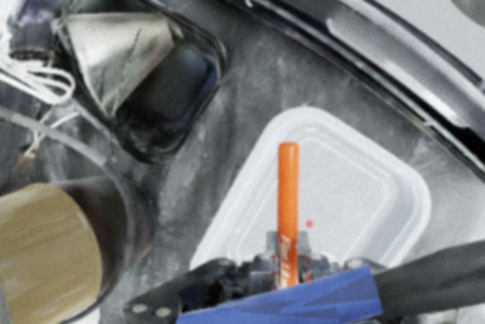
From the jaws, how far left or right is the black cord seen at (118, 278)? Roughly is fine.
Roughly 5 in to the left for the black cord seen at (118, 278).
